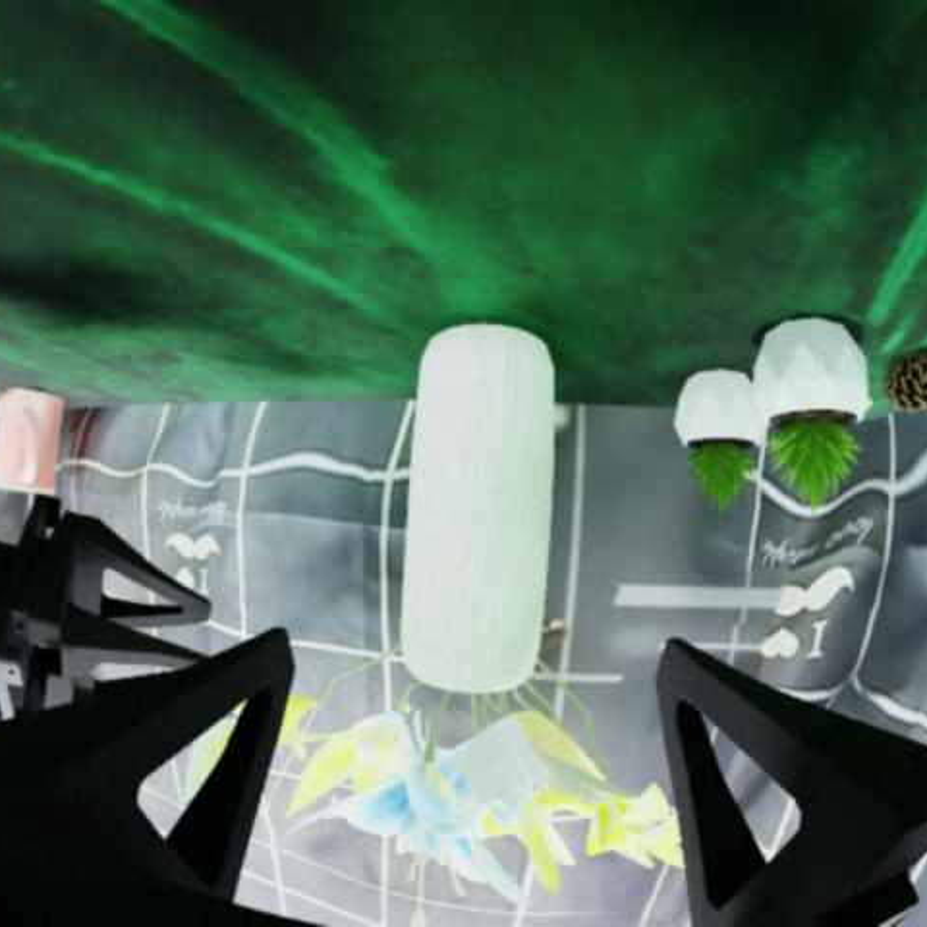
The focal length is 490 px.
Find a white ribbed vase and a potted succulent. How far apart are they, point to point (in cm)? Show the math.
White ribbed vase: at (499, 605), depth ≈ 21.8 cm
Potted succulent: at (810, 416), depth ≈ 17.6 cm
Gap in the image plane ≈ 16.2 cm
Depth gap = 21.8 - 17.6 = 4.2 cm
Straight-line distance = √(gap in the image plane² + depth gap²) = √(16.2² + 4.2²) = 16.7 cm
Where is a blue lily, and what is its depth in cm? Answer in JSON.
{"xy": [375, 810], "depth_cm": 21.2}
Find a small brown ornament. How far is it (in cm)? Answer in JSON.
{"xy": [902, 385], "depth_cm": 17.6}
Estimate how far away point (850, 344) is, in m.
0.161
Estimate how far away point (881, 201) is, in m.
0.087
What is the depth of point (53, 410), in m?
0.466
